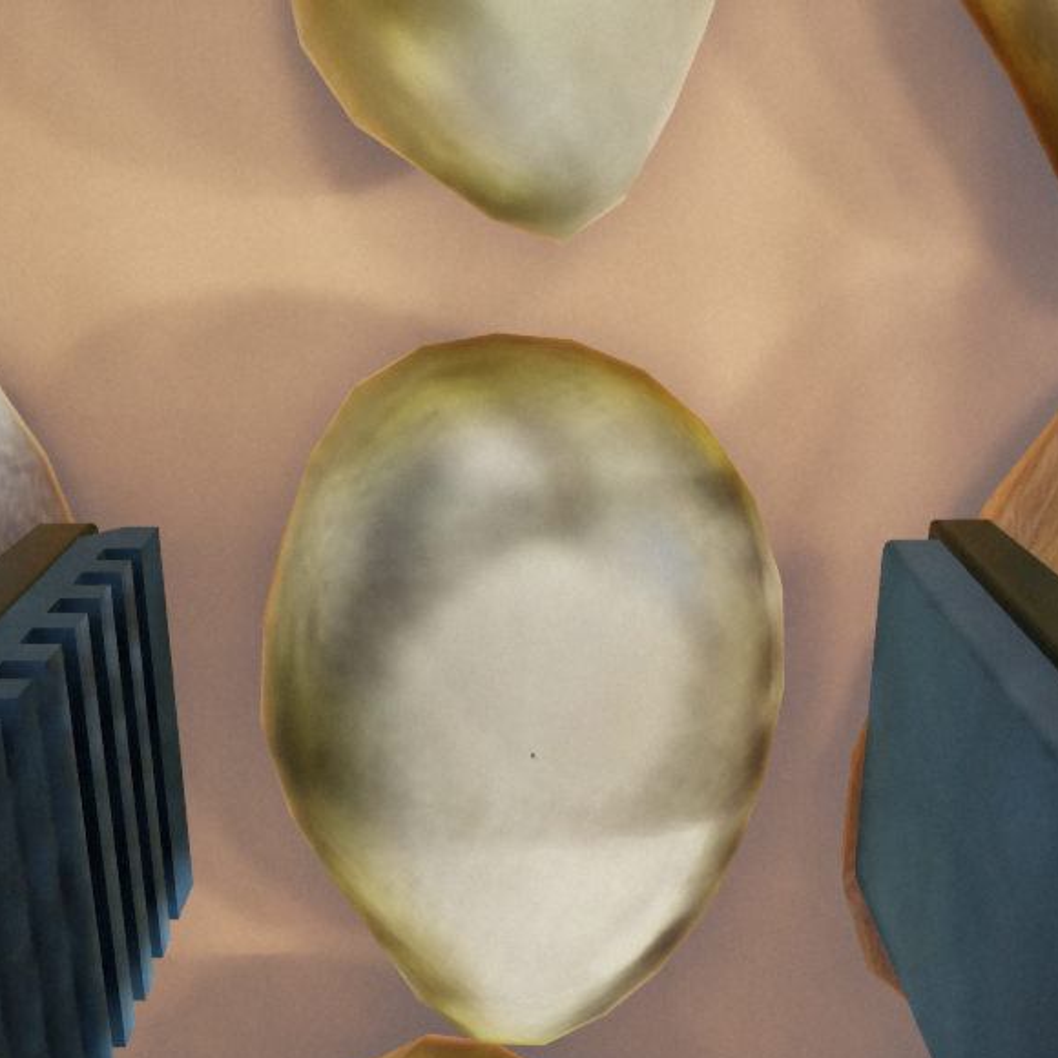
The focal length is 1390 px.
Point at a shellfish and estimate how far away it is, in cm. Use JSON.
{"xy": [535, 637], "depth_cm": 8.6}
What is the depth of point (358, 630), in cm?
8.6
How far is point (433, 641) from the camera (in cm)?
8.5
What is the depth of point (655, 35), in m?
0.070
